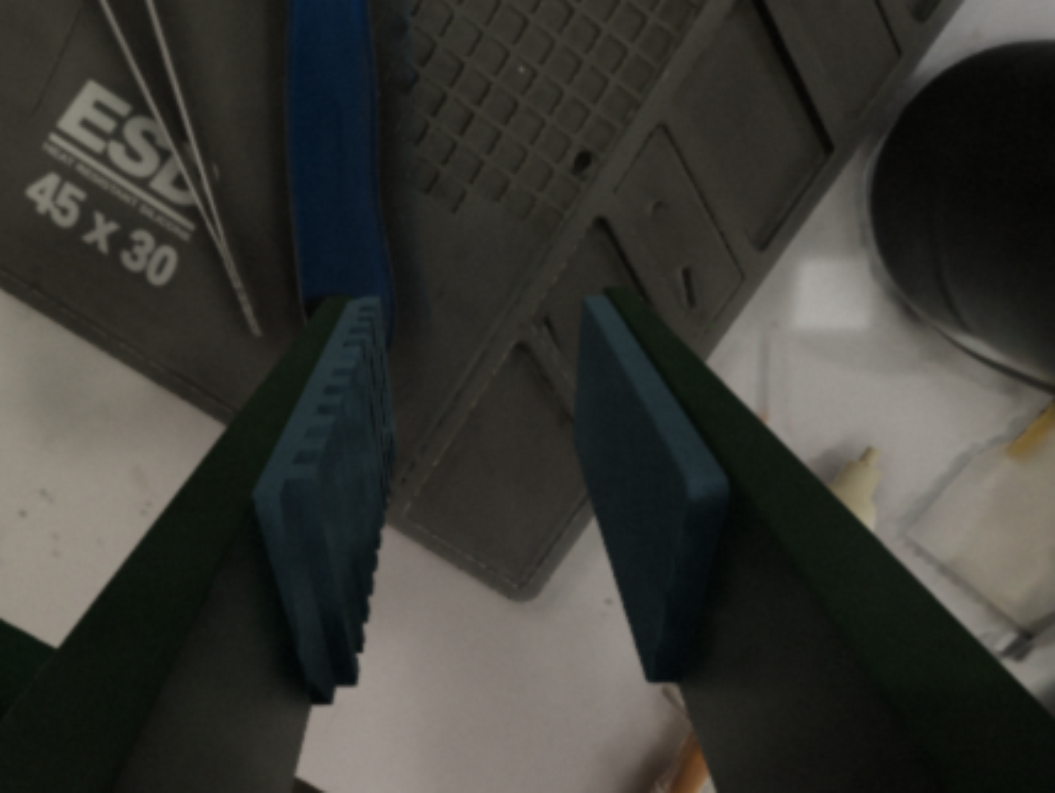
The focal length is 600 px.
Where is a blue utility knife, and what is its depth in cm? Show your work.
Position in the image: (327, 163)
Edges: (285, 64), (374, 58)
Size in pixels = √((374 − 285)² + (64 − 58)²) = 89 px
True size ≈ 2.0 cm
Depth = focal length × true size / size in pixels = 600 × 2.0 / 89 = 13.5 cm
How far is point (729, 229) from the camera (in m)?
0.149
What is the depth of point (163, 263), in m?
0.155
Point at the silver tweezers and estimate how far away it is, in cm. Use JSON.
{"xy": [222, 227], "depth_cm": 14.7}
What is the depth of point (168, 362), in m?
0.160
